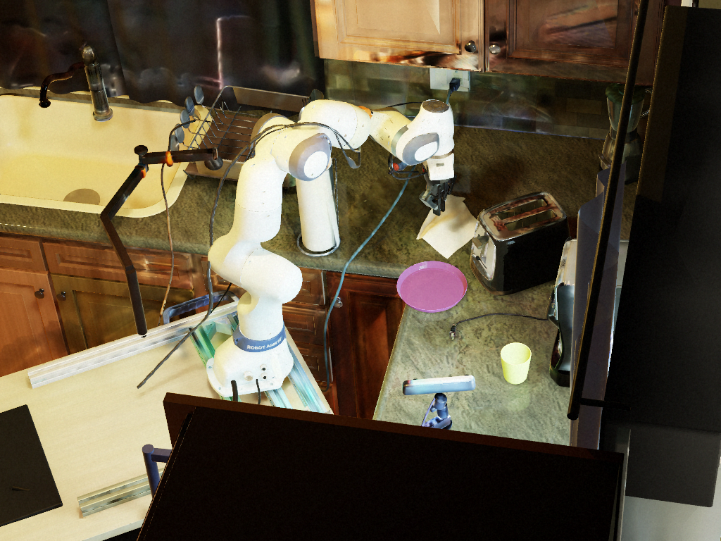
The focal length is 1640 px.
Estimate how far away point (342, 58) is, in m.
4.24
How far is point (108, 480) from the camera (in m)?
4.03
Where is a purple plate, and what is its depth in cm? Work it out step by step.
Location: (426, 296)
Edges: (396, 287), (466, 287)
Size in the image = 466 − 396 = 70 px
Physical size ≈ 18.5 cm
Distance from the camera = focal length × physical size / size in the image = 1640 × 18.5 / 70 = 433.4 cm
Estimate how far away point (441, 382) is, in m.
3.79
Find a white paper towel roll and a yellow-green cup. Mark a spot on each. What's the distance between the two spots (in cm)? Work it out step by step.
White paper towel roll: at (318, 206), depth ≈ 435.2 cm
Yellow-green cup: at (515, 372), depth ≈ 403.4 cm
Difference across the image ≈ 64.7 cm
Depth difference = 435.2 − 403.4 = 31.8 cm
Total distance = √(difference across the image² + depth difference²) = √(64.7² + 31.8²) = 72.1 cm
